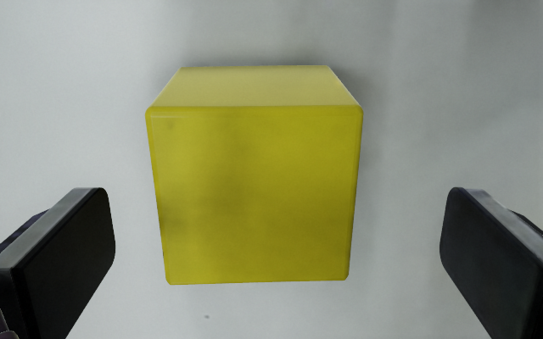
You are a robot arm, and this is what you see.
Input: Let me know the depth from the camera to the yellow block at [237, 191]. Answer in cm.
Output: 10.1 cm
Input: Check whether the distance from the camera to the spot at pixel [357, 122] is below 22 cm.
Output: yes
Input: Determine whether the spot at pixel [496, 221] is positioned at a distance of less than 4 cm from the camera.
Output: no
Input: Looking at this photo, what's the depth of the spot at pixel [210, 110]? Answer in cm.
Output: 9.3 cm
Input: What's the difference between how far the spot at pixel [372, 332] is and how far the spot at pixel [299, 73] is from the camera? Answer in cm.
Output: 6.0 cm
